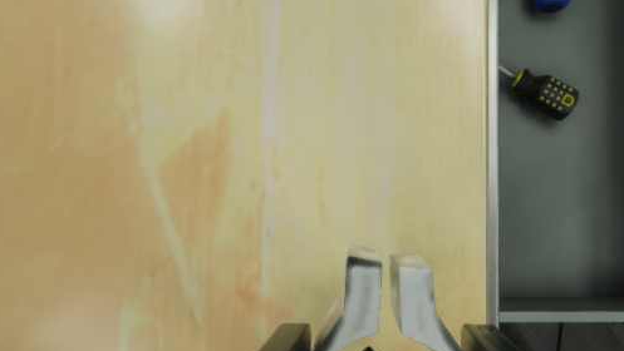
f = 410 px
1. Tell me the distance from the viewpoint to the yellow black screwdriver at x=543, y=97.
(a) 12.7 centimeters (b) 21.4 centimeters (c) 36.0 centimeters (d) 60.5 centimeters
(c) 36.0 centimeters
2. How far from the camera would you say point x=581, y=80 is?
(a) 38.3 centimeters (b) 68.1 centimeters
(a) 38.3 centimeters
3. Camera-to-point x=224, y=25 range?
(a) 1.4 centimeters (b) 3.0 centimeters (c) 14.3 centimeters (d) 6.6 centimeters
(c) 14.3 centimeters
4. Give the depth of point x=166, y=183 relative to the camera.
(a) 14.3 centimeters (b) 7.0 centimeters
(a) 14.3 centimeters
5. what is distance of point x=93, y=311 to the camera
(a) 14.4 centimeters (b) 1.8 centimeters (c) 7.2 centimeters (d) 3.6 centimeters
(a) 14.4 centimeters
6. is point x=482, y=288 more distant from the lens than point x=43, y=67
(a) No (b) Yes
(a) No
7. how far between the yellow black screwdriver at x=543, y=97 and point x=93, y=311
(a) 58.8 centimeters (b) 37.7 centimeters
(b) 37.7 centimeters
